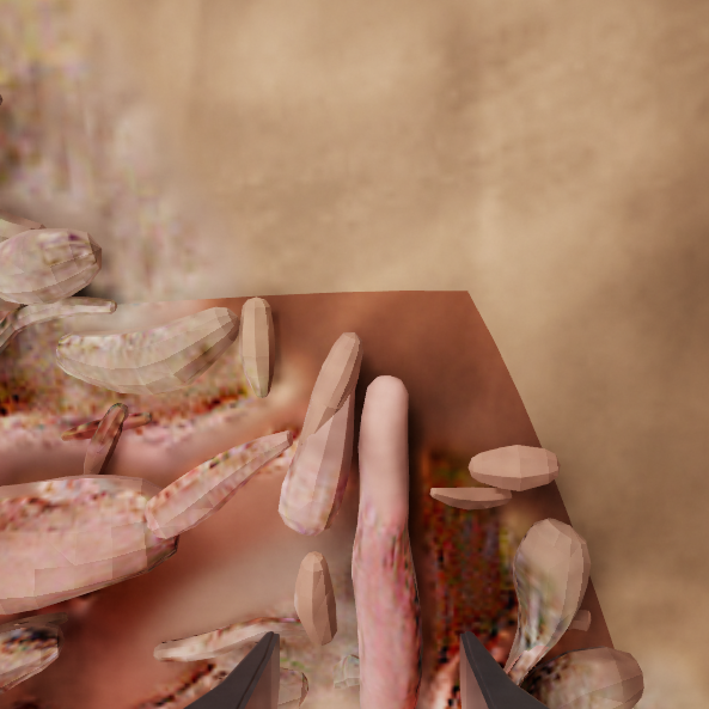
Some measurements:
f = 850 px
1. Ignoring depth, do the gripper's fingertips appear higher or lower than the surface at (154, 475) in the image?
The gripper's fingertips are lower in the image.
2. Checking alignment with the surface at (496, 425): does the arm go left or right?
Confirmed: right.
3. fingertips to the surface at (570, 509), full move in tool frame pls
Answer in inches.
You'd move 1.8 in right, 1.2 in up and 0.4 in forward.
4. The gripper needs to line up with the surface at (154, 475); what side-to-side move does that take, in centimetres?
That's 4.8 cm left.
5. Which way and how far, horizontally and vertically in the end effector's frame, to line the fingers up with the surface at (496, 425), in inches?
You'd move 1.1 in right and 2.0 in up.
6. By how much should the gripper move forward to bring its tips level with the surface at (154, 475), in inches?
0.3 in along the approach axis.
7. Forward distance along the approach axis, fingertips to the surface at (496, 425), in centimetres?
0.5 cm in the pointing direction.
